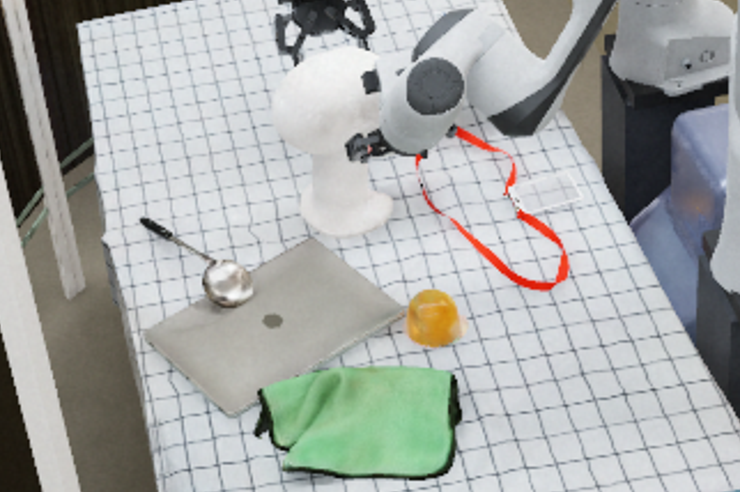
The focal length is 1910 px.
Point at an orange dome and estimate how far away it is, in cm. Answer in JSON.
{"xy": [421, 320], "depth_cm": 255.7}
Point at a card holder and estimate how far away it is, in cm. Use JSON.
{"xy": [550, 191], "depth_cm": 278.3}
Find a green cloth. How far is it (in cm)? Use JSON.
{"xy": [401, 426], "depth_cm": 244.3}
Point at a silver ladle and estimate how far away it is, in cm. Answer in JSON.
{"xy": [226, 286], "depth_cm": 269.1}
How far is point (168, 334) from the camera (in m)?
2.645
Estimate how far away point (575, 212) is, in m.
2.754
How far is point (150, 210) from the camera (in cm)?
289.2
